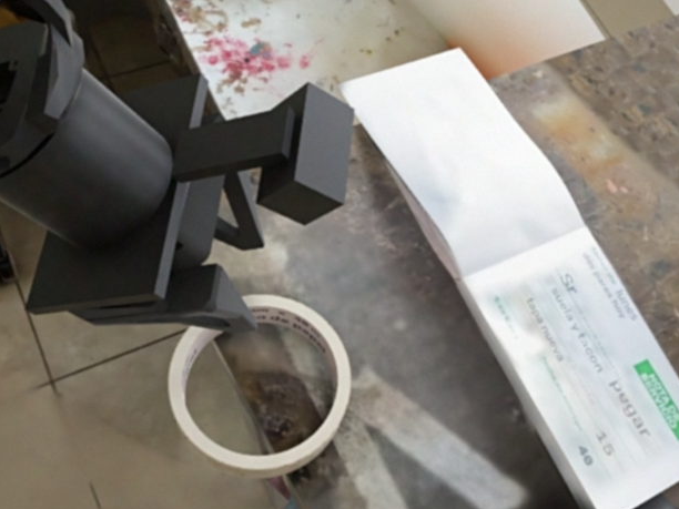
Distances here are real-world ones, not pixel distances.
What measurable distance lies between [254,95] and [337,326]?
1.814 feet

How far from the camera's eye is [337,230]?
49.4 centimetres

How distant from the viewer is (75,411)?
60.38 inches

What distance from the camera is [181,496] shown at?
1.488 metres

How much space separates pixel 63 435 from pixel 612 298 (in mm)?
1277

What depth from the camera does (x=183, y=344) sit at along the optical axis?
42.4cm

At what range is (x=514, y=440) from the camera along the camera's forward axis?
44.8cm

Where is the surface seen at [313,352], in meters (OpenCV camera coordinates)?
(-0.014, 0.057, 0.458)

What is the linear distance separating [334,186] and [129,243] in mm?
88

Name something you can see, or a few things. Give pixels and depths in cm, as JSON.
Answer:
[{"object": "open white receipt book", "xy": [473, 169], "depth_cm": 51.0}]

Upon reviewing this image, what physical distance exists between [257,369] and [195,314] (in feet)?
0.419

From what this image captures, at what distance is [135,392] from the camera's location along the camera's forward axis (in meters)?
1.562

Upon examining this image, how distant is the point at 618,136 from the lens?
1.813ft

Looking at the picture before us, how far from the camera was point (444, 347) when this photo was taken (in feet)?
1.536

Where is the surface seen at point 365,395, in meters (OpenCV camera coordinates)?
(0.016, 0.081, 0.450)
